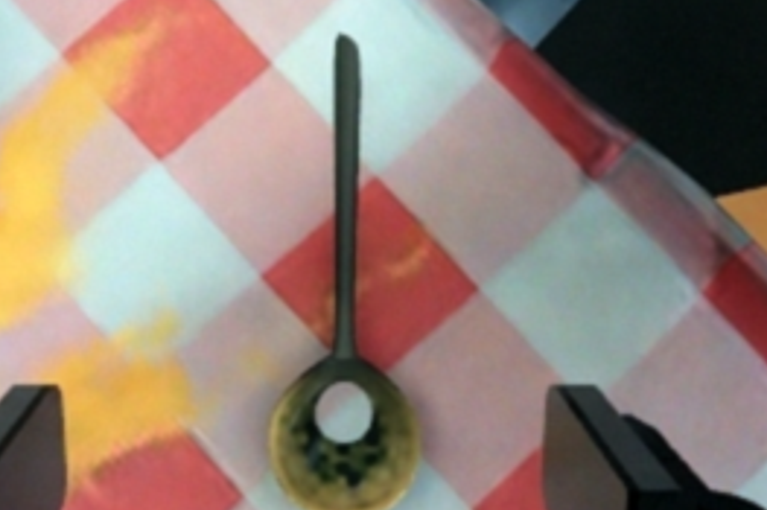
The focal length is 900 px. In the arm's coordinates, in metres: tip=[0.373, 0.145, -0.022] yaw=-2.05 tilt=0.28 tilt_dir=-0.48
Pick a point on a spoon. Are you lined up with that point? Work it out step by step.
Spoon: pixel (371, 470)
Where the gripper would land: (305, 382)
Gap right in the image ≈ 0.016 m
Gap up in the image ≈ -0.022 m
Image right, in the arm's axes = (cos(yaw), sin(yaw)) = (cos(-2.05), sin(-2.05)) = (-0.461, -0.887)
Image up, in the arm's axes = (-sin(yaw), cos(yaw)) = (0.887, -0.461)
Move = gap right × image right + gap up × image up = 0.016 × (-0.461, -0.887) + (-0.022) × (0.887, -0.461) = (-0.027, -0.004) m
Goal = tip + move = (0.373, 0.145) + (-0.027, -0.004) = (0.346, 0.141) m
Distance to move = √((-0.027)² + (-0.004)²) = 0.027 m
Lined up (within 0.02 m)? 0.027 ≥ 0.02, so no
